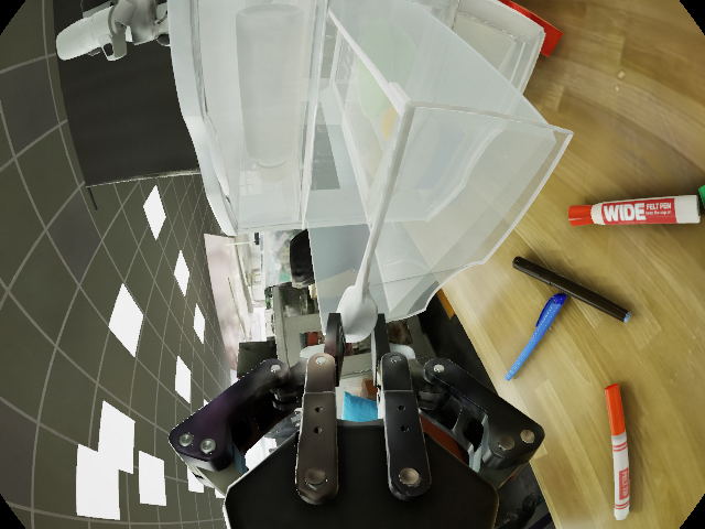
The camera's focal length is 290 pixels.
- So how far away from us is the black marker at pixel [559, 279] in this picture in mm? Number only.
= 216
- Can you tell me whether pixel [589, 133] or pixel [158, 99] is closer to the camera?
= pixel [589, 133]
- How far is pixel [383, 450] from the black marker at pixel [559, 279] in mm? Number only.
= 228
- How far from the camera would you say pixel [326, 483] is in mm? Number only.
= 63
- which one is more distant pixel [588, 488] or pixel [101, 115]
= pixel [101, 115]
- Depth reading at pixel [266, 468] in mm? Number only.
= 71
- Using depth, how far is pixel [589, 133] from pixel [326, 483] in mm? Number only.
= 286
